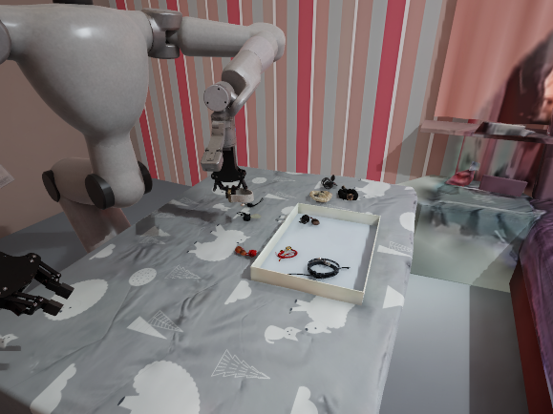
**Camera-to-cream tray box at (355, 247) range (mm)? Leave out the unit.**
831

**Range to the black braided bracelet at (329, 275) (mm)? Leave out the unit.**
723

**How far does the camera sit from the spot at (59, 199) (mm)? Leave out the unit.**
1129

